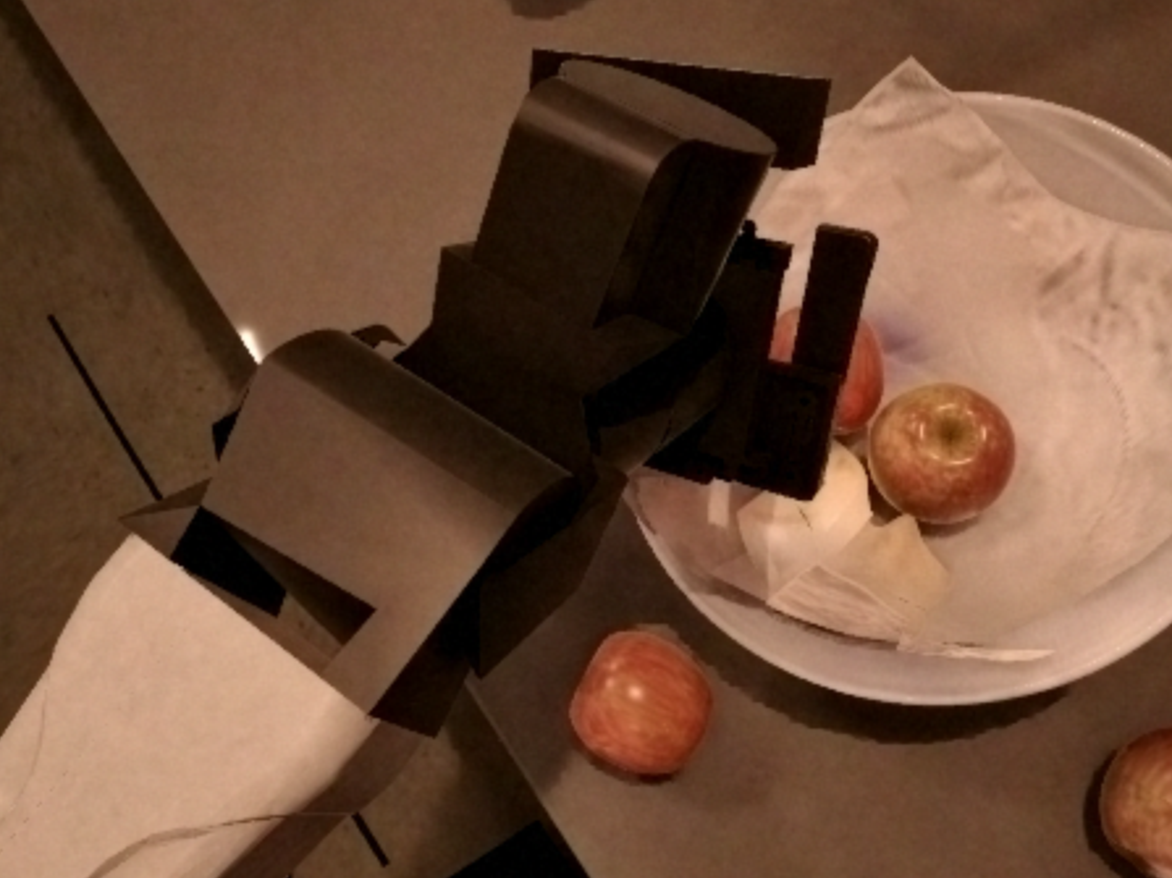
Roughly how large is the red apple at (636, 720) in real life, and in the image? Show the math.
Real size ~ 7.3 cm
Edge pixels: (614, 765), (674, 645)
Size in the image = sqrt((674 - 614)**2 + (765 - 645)**2) = 134 px
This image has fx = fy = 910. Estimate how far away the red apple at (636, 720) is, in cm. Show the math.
Distance = focal length * real size / size in the image = 910 * 7.3 / 134 = 49.6 cm
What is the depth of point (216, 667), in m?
0.17
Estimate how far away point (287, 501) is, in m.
0.18
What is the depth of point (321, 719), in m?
0.16
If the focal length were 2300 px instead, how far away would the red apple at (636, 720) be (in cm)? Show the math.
Distance = focal length * real size / size in the image = 2300 * 7.3 / 134 = 125.3 cm
